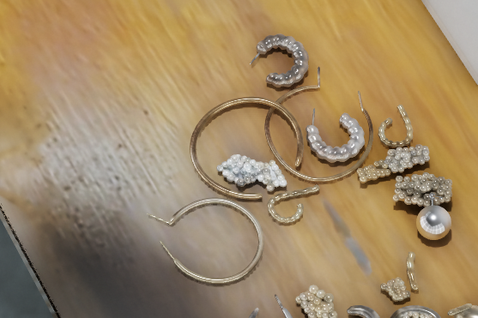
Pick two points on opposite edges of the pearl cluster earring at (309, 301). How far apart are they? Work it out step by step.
Physical size ≈ 1.8 cm
Edges: (295, 301), (332, 301)
Size in pixels = 332 - 295 = 37 px
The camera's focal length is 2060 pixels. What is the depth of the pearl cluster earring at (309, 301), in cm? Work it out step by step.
Distance = focal length · physical size / size in pixels = 2060 · 1.8 / 37 = 100.2 cm
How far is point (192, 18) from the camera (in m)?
1.071
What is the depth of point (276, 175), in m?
1.018
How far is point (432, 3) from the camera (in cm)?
106.9
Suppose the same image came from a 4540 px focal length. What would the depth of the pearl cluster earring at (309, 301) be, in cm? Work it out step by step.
Distance = focal length · physical size / size in pixels = 4540 · 1.8 / 37 = 220.9 cm
